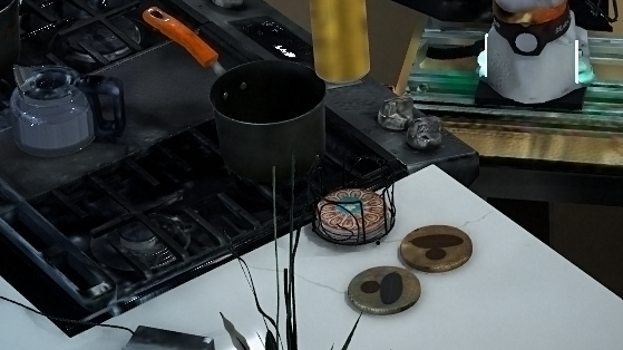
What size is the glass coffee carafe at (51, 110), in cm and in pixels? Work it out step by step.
True size ≈ 16.8 cm
Endpoints: (10, 109), (124, 112)
Apparent size = √((124 − 10)² + (112 − 109)²) = 114 px
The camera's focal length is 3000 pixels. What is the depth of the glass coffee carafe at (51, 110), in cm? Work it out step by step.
Distance from the camera = focal length × true size ÷ apparent size = 3000 × 16.8 ÷ 114 = 442.1 cm
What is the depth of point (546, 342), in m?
3.977
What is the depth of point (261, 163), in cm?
426.6
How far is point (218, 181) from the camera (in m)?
4.394
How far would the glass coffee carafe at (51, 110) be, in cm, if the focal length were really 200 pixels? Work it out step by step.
Distance from the camera = focal length × true size ÷ apparent size = 200 × 16.8 ÷ 114 = 29.5 cm
